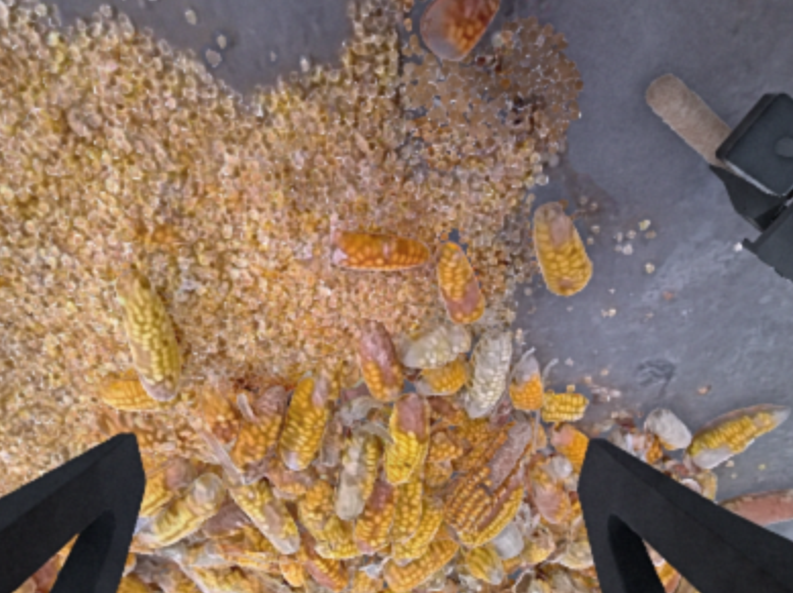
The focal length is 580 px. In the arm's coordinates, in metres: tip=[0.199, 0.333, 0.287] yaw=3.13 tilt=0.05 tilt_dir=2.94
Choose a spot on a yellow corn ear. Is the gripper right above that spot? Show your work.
Yellow corn ear: pixel (565, 274)
Going straight down, the gripper lands at: (341, 125)
Error right in the picture ≈ 0.177 m
Error up in the picture ≈ -0.107 m
Picture right, in the arm's axes = (cos(yaw), sin(yaw)) = (cos(3.13), sin(3.13)) = (-1.000, 0.012)
Picture up, in the arm's axes = (-sin(yaw), cos(yaw)) = (-0.012, -1.000)
Move = error right · picture right + error up · picture up = 0.177 · (-1.000, 0.012) + (-0.107) · (-0.012, -1.000) = (-0.176, 0.109) m
Goal = tip + move = (0.199, 0.333) + (-0.176, 0.109) = (0.023, 0.442) m
Distance to move = √((-0.176)² + 0.109²) = 0.207 m
Lined up (within 0.02 m)? 0.207 ≥ 0.02, so no
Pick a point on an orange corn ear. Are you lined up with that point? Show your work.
Orange corn ear: pixel (367, 245)
Going straight down, the gripper lands at: (341, 125)
Error right in the picture ≈ 0.020 m
Error up in the picture ≈ -0.086 m
Picture right, in the arm's axes = (cos(yaw), sin(yaw)) = (cos(3.13), sin(3.13)) = (-1.000, 0.012)
Picture up, in the arm's axes = (-sin(yaw), cos(yaw)) = (-0.012, -1.000)
Move = error right · picture right + error up · picture up = 0.020 · (-1.000, 0.012) + (-0.086) · (-0.012, -1.000) = (-0.019, 0.086) m
Goal = tip + move = (0.199, 0.333) + (-0.019, 0.086) = (0.180, 0.419) m
Distance to move = √((-0.019)² + 0.086²) = 0.088 m
Lined up (within 0.02 m)? 0.088 ≥ 0.02, so no
